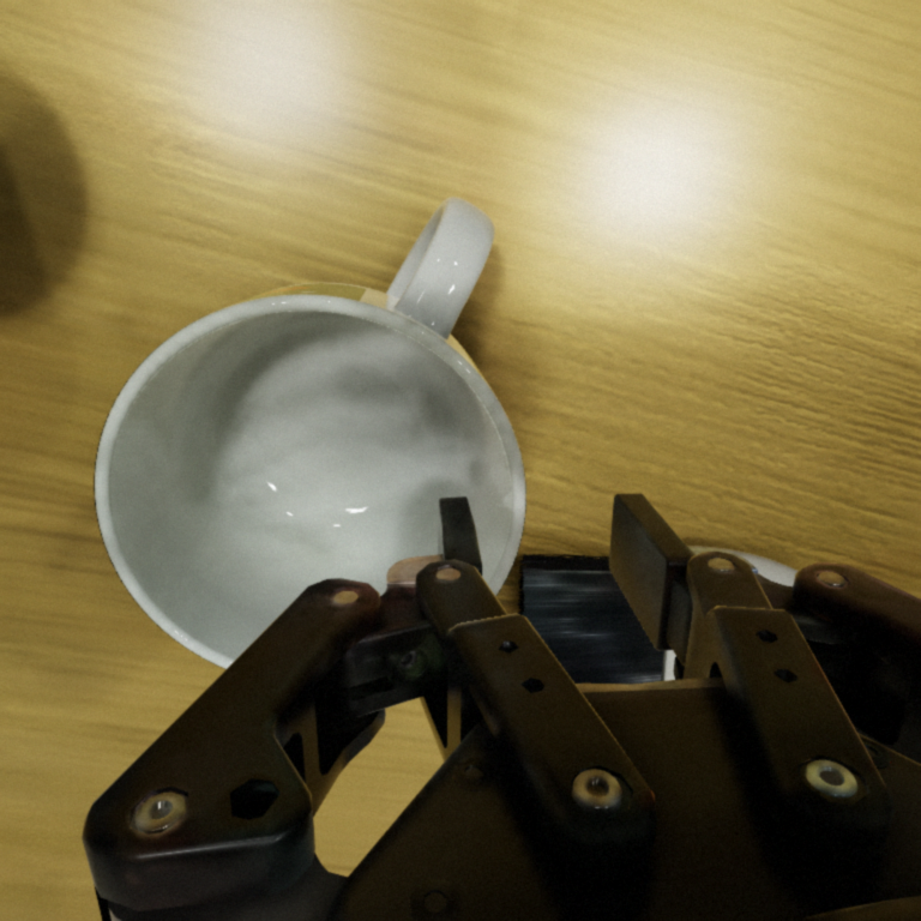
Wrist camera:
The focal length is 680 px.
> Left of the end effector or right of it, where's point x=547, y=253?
Right, I think.
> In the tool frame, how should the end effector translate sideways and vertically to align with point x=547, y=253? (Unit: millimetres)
It's 22 millimetres to the right and 60 millimetres up in the gripper's frame.
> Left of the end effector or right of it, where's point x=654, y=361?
Right, I think.
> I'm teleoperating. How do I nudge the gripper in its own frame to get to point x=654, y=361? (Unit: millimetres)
Measured from the fingertips in the tool frame, point x=654, y=361 lies 68 millimetres to the right, 18 millimetres up and 113 millimetres forward.
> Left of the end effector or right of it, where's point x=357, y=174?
Left, I think.
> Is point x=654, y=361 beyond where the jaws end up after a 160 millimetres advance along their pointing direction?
No
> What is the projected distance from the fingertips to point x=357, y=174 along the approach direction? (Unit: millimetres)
I'd say 113 millimetres.
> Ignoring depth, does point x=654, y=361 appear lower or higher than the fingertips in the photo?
Point x=654, y=361 is higher in the photo.
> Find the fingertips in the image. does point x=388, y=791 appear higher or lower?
Point x=388, y=791 is lower in the image.
